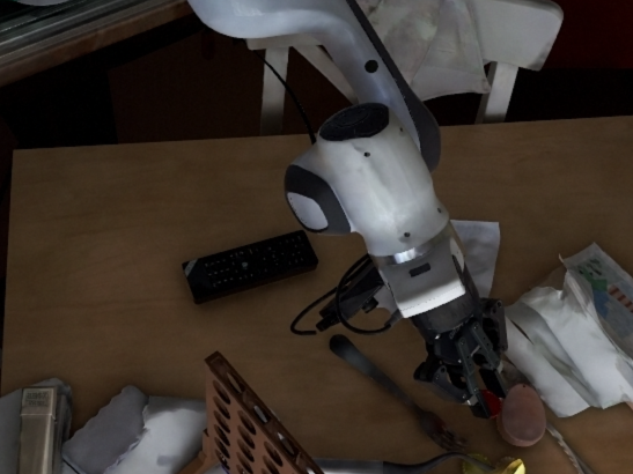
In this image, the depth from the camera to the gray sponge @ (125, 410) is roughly 930 mm.
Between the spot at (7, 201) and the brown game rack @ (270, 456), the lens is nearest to the brown game rack @ (270, 456).
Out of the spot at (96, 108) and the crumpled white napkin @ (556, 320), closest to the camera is the crumpled white napkin @ (556, 320).
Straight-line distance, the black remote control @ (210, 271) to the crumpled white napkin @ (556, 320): 412 mm.
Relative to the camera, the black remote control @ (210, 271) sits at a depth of 1029 mm.
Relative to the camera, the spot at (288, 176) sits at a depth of 884 mm.
